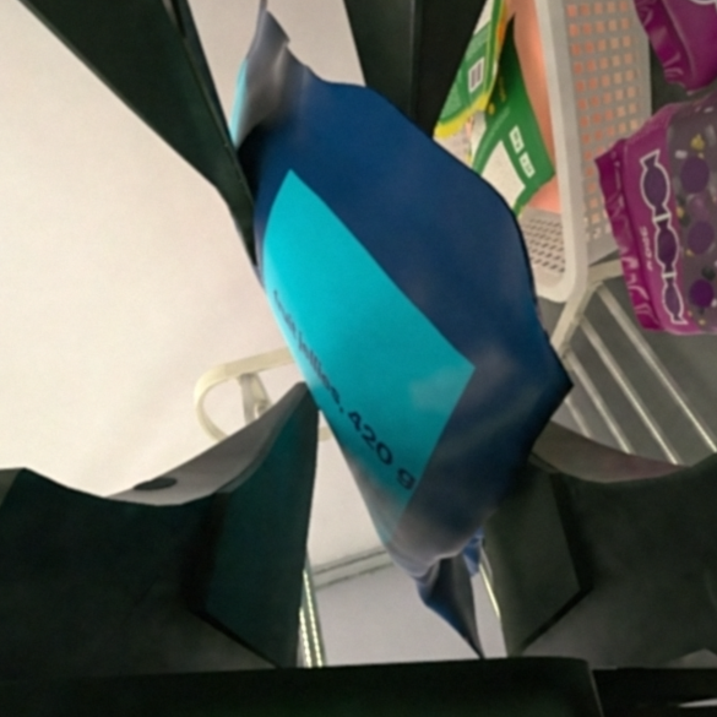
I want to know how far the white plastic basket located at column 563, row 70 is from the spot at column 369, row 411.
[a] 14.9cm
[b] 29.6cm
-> b
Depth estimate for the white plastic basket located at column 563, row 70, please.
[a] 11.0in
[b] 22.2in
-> a
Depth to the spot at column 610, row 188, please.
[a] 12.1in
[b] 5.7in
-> a
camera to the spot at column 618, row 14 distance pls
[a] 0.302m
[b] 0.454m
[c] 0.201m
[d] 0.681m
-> a
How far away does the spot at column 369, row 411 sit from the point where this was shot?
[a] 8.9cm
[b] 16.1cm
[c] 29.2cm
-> a
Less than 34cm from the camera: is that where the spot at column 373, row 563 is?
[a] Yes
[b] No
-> b
